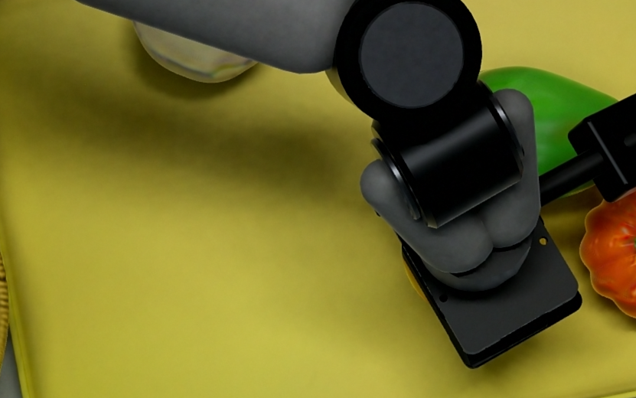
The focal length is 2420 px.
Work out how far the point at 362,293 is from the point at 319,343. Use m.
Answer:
roughly 0.04 m
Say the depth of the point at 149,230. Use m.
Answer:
roughly 1.33 m
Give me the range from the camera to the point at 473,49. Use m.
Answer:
roughly 1.04 m
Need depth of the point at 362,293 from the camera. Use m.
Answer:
roughly 1.32 m
